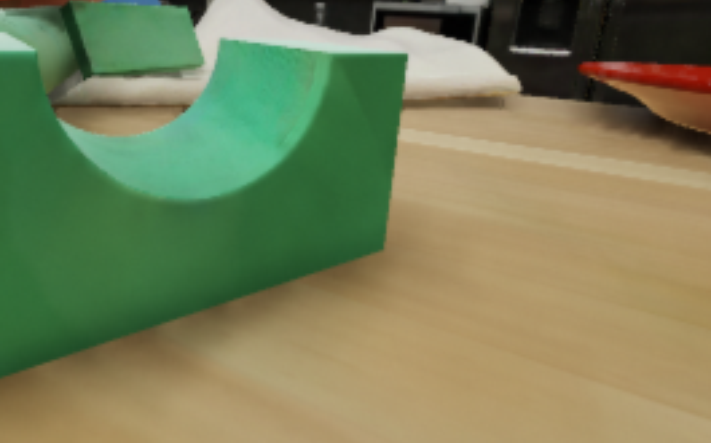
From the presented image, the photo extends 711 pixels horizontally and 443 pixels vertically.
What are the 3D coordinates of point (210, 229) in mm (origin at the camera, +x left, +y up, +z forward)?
(21, -1, 61)

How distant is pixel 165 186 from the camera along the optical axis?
5.9 cm

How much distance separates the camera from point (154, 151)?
74 millimetres

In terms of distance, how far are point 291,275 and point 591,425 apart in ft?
0.135

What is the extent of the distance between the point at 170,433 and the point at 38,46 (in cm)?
15.3

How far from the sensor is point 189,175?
0.065m

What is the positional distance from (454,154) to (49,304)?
0.448 feet

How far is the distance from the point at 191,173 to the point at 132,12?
0.184 m

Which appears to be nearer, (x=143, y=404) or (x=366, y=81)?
(x=143, y=404)

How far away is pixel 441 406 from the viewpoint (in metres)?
0.058

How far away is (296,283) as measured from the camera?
7.6cm

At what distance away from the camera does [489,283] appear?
85 mm

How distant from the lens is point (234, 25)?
15.01 inches

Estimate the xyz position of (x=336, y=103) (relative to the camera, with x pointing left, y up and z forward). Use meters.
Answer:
(0.004, 0.019, 0.069)

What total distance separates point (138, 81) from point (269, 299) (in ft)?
0.511

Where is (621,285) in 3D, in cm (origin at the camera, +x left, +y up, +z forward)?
(-4.3, -0.9, 9.0)

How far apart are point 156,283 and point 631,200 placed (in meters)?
0.124

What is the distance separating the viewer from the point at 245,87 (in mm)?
79

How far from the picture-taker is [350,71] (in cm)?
6.8
